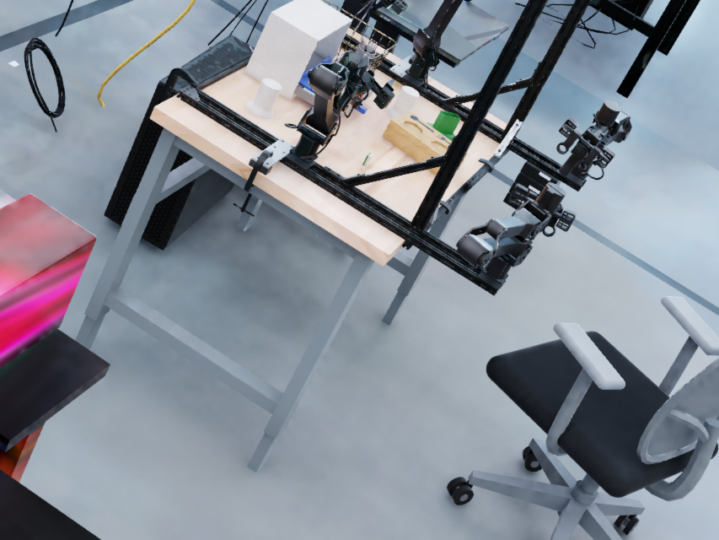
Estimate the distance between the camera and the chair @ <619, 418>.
14.5 feet.
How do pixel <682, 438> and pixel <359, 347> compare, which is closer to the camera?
Pixel <682, 438>.
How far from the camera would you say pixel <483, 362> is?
17.6 feet.
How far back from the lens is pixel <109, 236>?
16.4 feet.
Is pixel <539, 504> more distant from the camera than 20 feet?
No.
